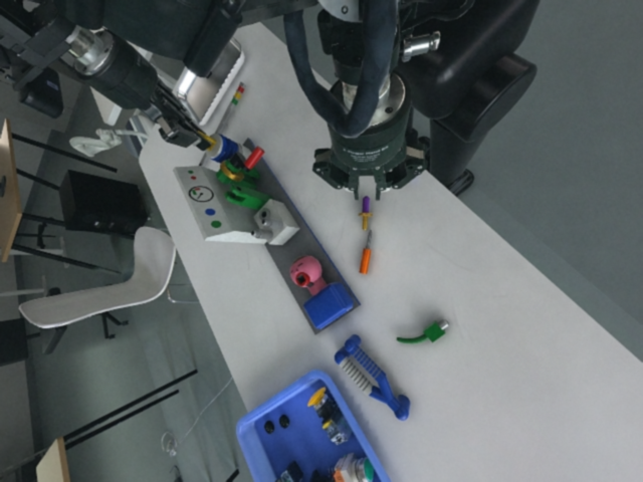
Measure the straight-line distance from the yellow push button switch near column 320, row 401 to the spot at column 585, row 260. Answer in cm. Tell me briefly. -> The distance is about 103.7 cm.
between the green connector near column 435, row 327 and the crank near column 237, row 163 which is further from camera
Tell me briefly. -> The more distant is the crank.
How far into the scene is the spot at column 429, row 365, counting from the camera, in cm? Tell me briefly. -> It's roughly 32.5 cm from the lens.
Depth ordering question: the yellow push button switch near column 320, row 401 in front of the spot at column 585, row 260 relative to the camera? (Y/N) -> Y
How far away from the viewer does the spot at column 146, row 232 sit, in cm? Tell me briefly. -> I'd estimate 133.6 cm.
